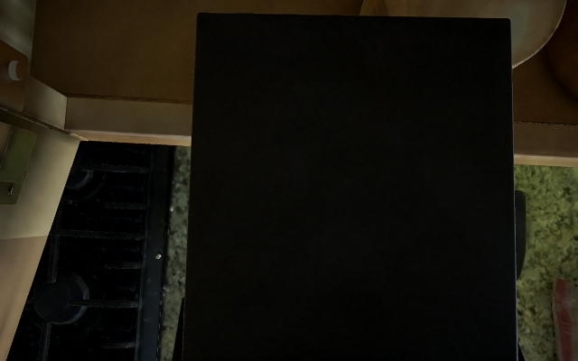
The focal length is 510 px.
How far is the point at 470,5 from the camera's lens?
0.234 m

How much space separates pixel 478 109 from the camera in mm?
112

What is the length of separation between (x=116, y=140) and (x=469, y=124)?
9.91 inches

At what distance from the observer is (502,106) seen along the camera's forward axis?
0.112 meters

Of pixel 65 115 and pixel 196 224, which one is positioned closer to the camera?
pixel 196 224

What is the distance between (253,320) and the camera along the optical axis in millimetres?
107

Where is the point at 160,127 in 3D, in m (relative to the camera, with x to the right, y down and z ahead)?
(-0.072, -0.029, 0.285)

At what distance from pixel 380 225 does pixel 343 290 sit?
1.6 centimetres

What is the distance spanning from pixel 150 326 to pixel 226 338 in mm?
721

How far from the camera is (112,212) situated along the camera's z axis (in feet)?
2.669

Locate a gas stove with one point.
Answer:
(53, 249)

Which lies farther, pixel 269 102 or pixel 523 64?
pixel 523 64

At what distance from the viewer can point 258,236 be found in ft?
0.357

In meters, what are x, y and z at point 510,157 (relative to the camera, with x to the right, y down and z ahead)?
(0.048, -0.005, 0.110)

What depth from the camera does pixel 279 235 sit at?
0.357 feet

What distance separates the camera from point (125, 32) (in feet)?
0.957

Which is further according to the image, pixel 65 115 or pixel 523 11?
pixel 65 115

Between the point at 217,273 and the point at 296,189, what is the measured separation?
25 millimetres
